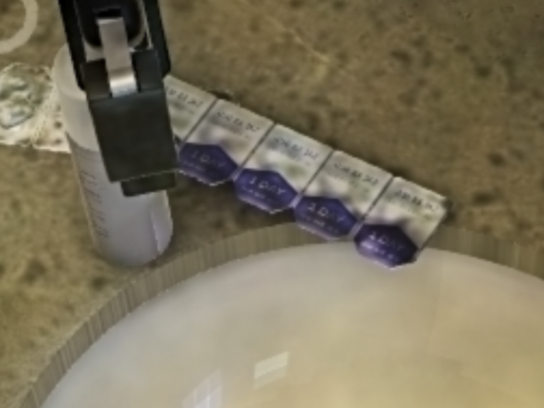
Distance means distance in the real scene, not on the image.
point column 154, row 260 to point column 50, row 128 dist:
88 millimeters.
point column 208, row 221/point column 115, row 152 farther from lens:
Point column 208, row 221.
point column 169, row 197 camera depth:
897 millimeters.
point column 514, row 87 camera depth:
918 millimeters.
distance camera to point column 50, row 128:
923 millimeters.
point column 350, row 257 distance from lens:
914 millimeters.
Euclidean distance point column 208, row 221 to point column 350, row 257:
70 millimeters.
